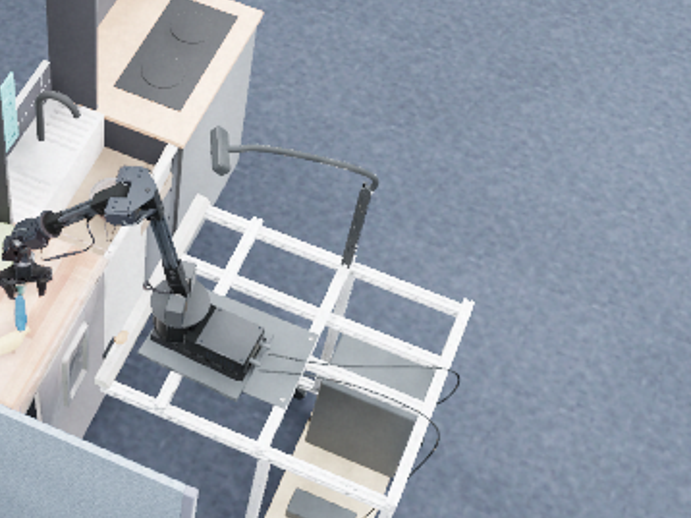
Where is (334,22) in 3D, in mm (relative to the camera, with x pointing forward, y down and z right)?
(3658, -672, -32)

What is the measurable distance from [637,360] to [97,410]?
129.3cm

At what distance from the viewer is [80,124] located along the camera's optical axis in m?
2.593

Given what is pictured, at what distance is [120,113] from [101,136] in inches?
2.71

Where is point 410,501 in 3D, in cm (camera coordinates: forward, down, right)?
(283.5, 53.2, 14.0)

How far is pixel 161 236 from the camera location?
2.078 meters

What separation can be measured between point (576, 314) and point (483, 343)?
258 millimetres

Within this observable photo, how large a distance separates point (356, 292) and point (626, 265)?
0.702m

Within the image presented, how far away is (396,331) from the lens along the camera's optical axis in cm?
308.6

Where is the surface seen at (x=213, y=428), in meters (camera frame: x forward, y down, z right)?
(2.247, 0.299, -0.233)

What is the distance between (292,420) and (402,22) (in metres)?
1.339

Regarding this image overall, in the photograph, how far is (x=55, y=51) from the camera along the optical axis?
2.519 metres

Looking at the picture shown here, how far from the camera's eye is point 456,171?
3405 millimetres

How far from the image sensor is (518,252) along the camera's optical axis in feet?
10.764

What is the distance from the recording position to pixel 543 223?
3.348 metres

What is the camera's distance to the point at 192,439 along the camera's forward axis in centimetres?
283.3

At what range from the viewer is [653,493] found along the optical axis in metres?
2.944
